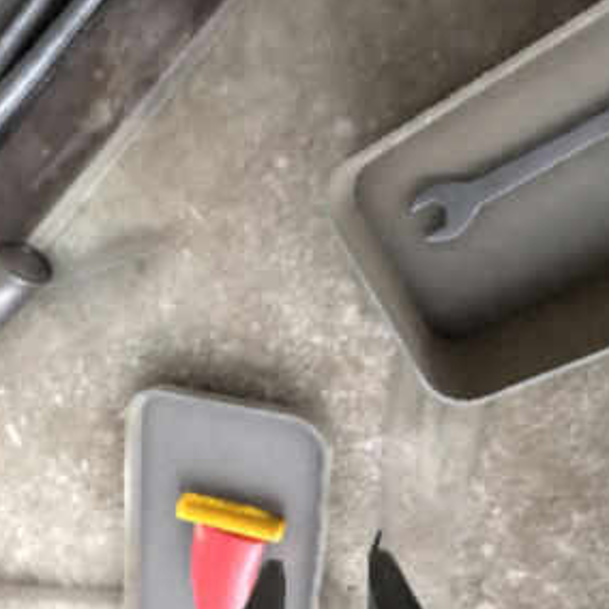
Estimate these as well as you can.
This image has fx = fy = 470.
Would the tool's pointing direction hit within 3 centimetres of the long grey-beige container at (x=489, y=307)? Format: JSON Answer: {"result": false}
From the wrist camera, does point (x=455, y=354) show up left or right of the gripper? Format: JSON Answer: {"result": "right"}
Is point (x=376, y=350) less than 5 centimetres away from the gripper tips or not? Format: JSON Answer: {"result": false}
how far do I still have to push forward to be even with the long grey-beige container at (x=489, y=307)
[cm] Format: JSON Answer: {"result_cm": 8}
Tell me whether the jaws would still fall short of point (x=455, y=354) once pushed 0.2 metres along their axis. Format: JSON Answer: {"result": false}
